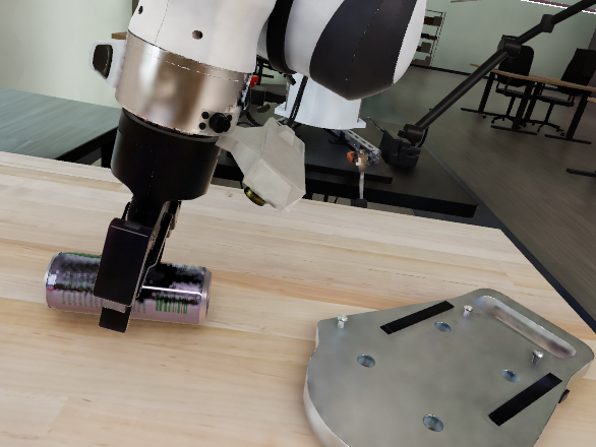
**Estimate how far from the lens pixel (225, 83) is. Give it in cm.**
It's about 29.8 cm away.

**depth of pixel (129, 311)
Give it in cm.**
It's roughly 35.0 cm from the lens.

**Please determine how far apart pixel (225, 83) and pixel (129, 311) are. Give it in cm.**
I get 18.5 cm.

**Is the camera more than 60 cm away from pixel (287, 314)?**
No.

